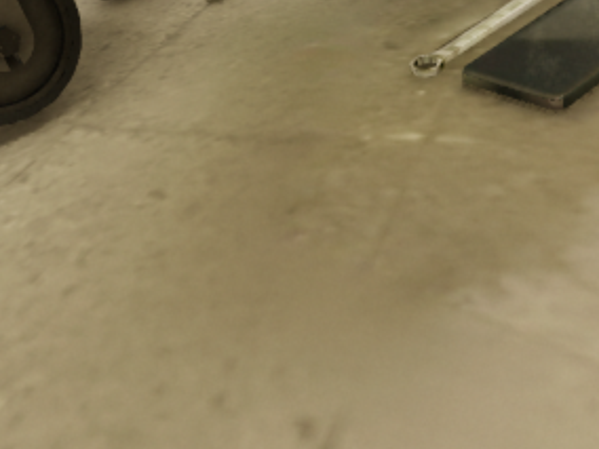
Q1. What is the depth value of the point at (x=589, y=279)?
A1. 280 millimeters

Q2. In this picture, how far from the camera is the point at (x=22, y=43)?
A2. 448 millimeters

Q3. the black phone at pixel (x=553, y=74) further than 200 millimeters from cam
(yes/no)
A3. Yes

Q4. What's the depth of the point at (x=114, y=412) in this frame?
A4. 280 millimeters

